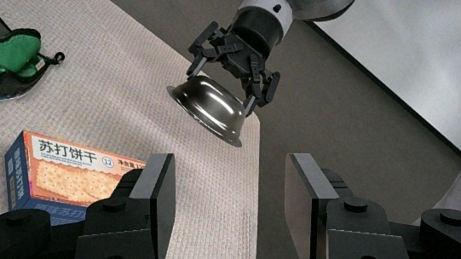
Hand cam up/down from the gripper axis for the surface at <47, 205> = down
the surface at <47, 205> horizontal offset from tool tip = 7.4 in to the left
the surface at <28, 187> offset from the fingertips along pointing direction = 13.0 in
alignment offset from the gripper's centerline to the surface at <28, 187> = 8.0 in to the left / 5.2 in down
